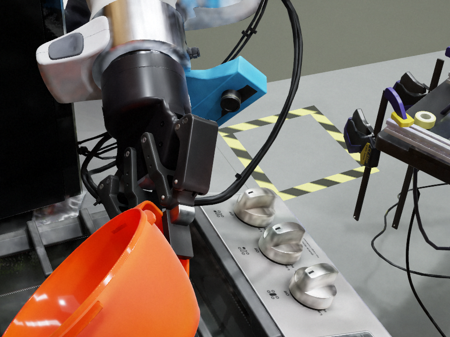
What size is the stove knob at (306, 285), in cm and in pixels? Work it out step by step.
Real size ≈ 5.1 cm
Edges: (288, 284), (335, 287)
Size in the image = √((335 - 288)² + (287 - 284)²) = 47 px
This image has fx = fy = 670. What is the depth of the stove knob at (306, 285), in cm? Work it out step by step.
Distance from the camera = focal length × real size / size in the image = 670 × 5.1 / 47 = 72.7 cm
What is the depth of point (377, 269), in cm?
207.8
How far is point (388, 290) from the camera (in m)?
2.010
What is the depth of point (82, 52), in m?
0.562
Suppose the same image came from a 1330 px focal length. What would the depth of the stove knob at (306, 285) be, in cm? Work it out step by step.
Distance from the camera = focal length × real size / size in the image = 1330 × 5.1 / 47 = 144.3 cm
